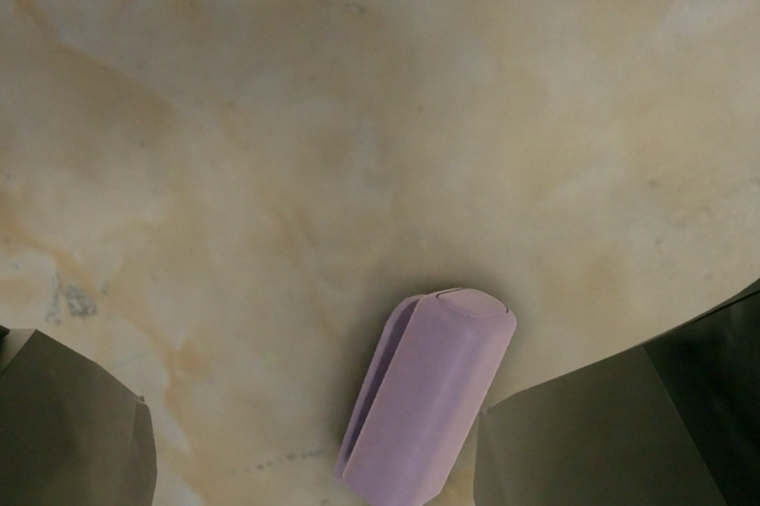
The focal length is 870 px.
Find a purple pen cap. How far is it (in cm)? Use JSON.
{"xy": [465, 327], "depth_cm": 14.8}
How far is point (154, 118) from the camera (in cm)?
17.2
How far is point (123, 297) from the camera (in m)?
0.183
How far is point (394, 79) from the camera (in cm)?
16.2
